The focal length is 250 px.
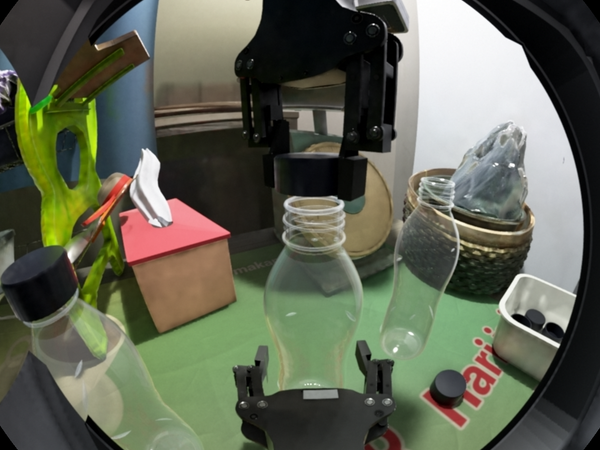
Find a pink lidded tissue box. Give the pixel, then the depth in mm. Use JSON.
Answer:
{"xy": [187, 282], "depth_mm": 308}

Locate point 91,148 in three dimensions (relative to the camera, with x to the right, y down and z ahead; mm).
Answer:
(-379, -139, 325)

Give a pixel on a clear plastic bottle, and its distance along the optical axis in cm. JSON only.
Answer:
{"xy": [421, 232], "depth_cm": 20.1}

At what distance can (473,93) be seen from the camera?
0.455 metres

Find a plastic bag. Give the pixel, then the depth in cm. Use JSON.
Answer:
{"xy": [488, 170], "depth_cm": 29.7}

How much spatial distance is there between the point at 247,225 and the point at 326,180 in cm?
72.9

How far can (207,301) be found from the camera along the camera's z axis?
0.337m

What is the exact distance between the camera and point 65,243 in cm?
20.6

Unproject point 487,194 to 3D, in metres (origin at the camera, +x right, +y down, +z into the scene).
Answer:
(0.286, -0.047, 0.303)

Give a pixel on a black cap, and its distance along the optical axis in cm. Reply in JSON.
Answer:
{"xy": [35, 284], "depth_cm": 5.5}

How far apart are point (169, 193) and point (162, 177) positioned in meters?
0.054

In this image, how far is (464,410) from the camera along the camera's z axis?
0.168 metres

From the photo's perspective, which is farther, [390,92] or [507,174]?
[507,174]

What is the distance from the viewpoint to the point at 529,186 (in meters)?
0.389

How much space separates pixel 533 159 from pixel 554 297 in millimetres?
317

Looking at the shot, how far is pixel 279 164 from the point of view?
0.381ft

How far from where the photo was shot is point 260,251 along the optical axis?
21.11 inches

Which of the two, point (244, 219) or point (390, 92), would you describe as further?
point (244, 219)

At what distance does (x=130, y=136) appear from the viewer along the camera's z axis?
0.427m

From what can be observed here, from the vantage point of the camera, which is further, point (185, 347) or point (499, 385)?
point (185, 347)

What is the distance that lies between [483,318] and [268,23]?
0.435 metres

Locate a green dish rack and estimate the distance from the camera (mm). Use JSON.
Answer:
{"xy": [54, 118], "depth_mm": 180}
